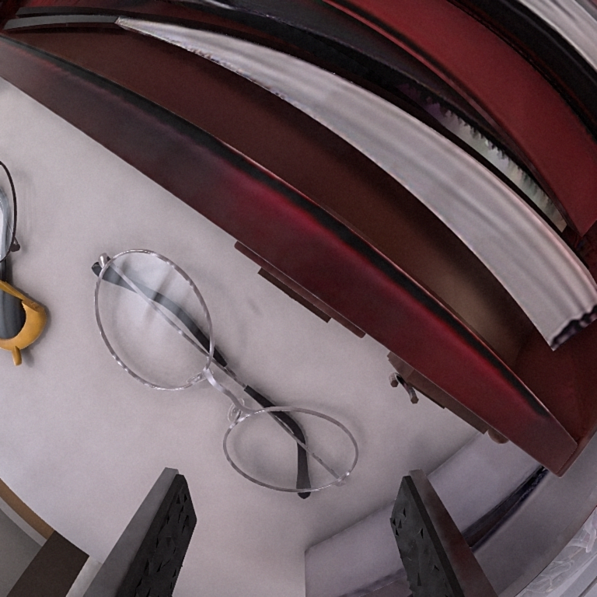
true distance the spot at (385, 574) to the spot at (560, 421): 3.7 inches
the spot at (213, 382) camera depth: 3.6 inches
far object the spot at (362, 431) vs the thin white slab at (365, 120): the spot at (362, 431)
